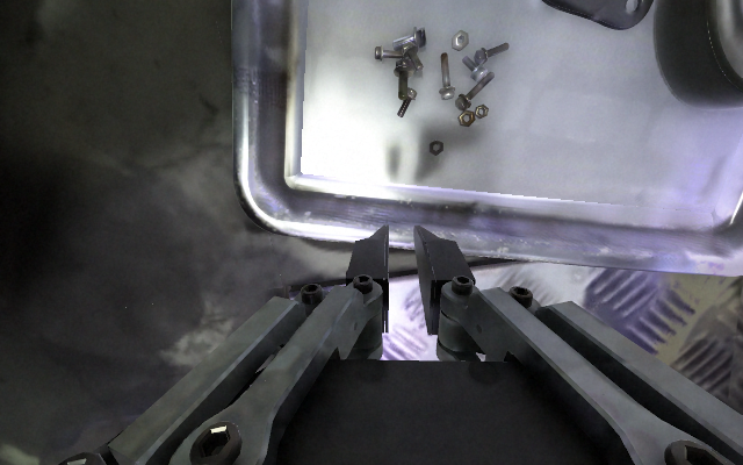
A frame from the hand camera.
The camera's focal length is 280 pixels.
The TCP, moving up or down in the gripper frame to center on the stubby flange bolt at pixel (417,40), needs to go 88 millimeters up.
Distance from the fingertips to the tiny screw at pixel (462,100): 80 millimeters.
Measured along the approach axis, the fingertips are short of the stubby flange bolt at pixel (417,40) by 45 millimeters.
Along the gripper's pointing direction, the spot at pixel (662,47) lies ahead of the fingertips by 51 millimeters.
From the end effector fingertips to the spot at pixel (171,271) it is 168 millimeters.
